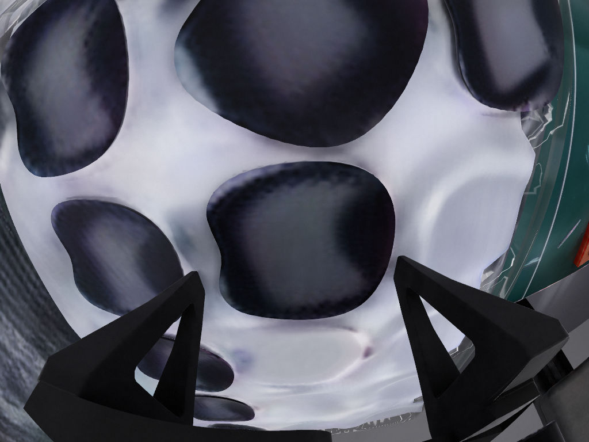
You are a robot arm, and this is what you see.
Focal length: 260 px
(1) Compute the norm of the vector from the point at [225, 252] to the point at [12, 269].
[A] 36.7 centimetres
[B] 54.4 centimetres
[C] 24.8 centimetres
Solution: C
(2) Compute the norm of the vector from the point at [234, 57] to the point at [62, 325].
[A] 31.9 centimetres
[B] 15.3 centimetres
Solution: A
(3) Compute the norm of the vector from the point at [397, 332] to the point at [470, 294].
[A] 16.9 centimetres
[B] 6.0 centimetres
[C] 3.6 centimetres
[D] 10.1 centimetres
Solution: D
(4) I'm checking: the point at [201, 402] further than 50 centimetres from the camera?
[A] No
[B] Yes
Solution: A
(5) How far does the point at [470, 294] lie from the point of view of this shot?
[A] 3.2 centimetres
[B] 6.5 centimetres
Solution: B
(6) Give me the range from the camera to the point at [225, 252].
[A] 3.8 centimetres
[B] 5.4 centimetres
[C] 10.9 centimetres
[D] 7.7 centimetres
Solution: C
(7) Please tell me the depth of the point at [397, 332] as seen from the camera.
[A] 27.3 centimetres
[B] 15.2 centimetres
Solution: B
